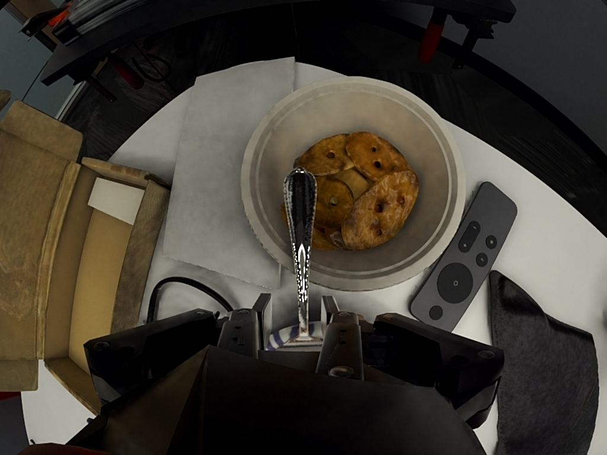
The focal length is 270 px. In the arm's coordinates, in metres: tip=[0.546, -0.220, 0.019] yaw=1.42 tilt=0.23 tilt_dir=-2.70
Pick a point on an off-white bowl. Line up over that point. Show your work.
Off-white bowl: at (261, 162)
Spot straight below the gripper: (307, 300)
Error right in the picture ≈ -0.027 m
Error up in the picture ≈ 0.099 m
Picture right, in the arm's axes = (cos(yaw), sin(yaw)) = (cos(1.42), sin(1.42)) = (0.150, 0.989)
Picture up, in the arm's axes = (-sin(yaw), cos(yaw)) = (-0.989, 0.150)
Move = error right × picture right + error up × picture up = -0.027 × (0.150, 0.989) + 0.099 × (-0.989, 0.150) = (-0.102, -0.012) m
Target = tip + move = (0.546, -0.220) + (-0.102, -0.012) = (0.444, -0.232) m
Distance to move = √((-0.102)² + (-0.012)²) = 0.103 m
Lined up to begin with (within 0.02 m)? 0.103 ≥ 0.02, so no
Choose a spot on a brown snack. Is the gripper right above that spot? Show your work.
Brown snack: at (362, 230)
Spot straight below the gripper: (307, 300)
Error right in the picture ≈ 0.043 m
Error up in the picture ≈ 0.055 m
Picture right, in the arm's axes = (cos(yaw), sin(yaw)) = (cos(1.42), sin(1.42)) = (0.150, 0.989)
Picture up, in the arm's axes = (-sin(yaw), cos(yaw)) = (-0.989, 0.150)
Move = error right × picture right + error up × picture up = 0.043 × (0.150, 0.989) + 0.055 × (-0.989, 0.150) = (-0.048, 0.051) m
Target = tip + move = (0.546, -0.220) + (-0.048, 0.051) = (0.498, -0.169) m
Distance to move = √((-0.048)² + 0.051²) = 0.070 m
Lined up (within 0.02 m)? 0.070 ≥ 0.02, so no
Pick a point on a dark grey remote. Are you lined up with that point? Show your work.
Dark grey remote: at (487, 239)
Spot straight below the gripper: (307, 300)
Error right in the picture ≈ 0.156 m
Error up in the picture ≈ 0.046 m
Picture right, in the arm's axes = (cos(yaw), sin(yaw)) = (cos(1.42), sin(1.42)) = (0.150, 0.989)
Picture up, in the arm's axes = (-sin(yaw), cos(yaw)) = (-0.989, 0.150)
Move = error right × picture right + error up × picture up = 0.156 × (0.150, 0.989) + 0.046 × (-0.989, 0.150) = (-0.022, 0.161) m
Target = tip + move = (0.546, -0.220) + (-0.022, 0.161) = (0.524, -0.059) m
Distance to move = √((-0.022)² + 0.161²) = 0.162 m
Lined up (within 0.02 m)? 0.162 ≥ 0.02, so no
